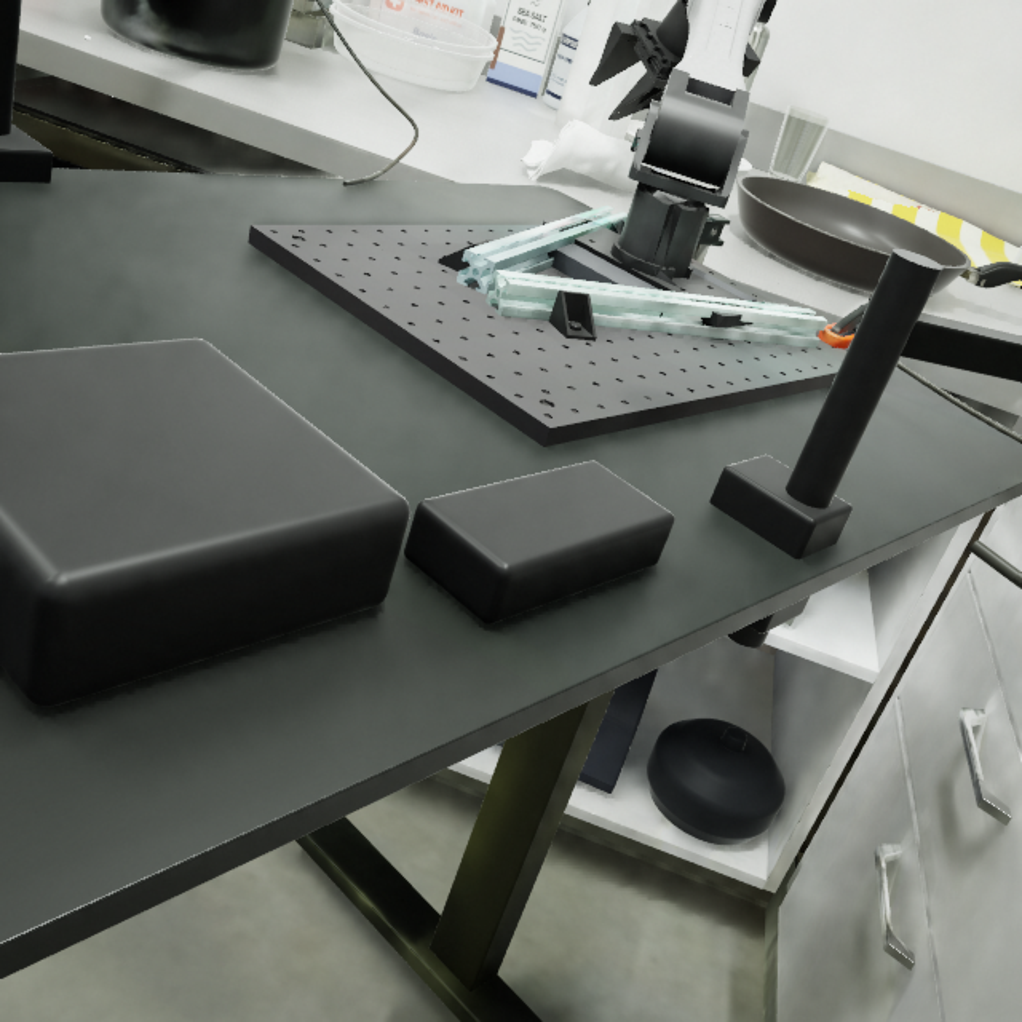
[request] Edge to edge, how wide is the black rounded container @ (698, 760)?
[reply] approx. 0.20m
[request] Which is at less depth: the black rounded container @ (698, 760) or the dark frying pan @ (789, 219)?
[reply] the dark frying pan
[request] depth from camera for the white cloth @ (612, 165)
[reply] approx. 1.49m
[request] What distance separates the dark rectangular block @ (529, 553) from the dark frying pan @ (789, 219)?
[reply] approx. 1.01m
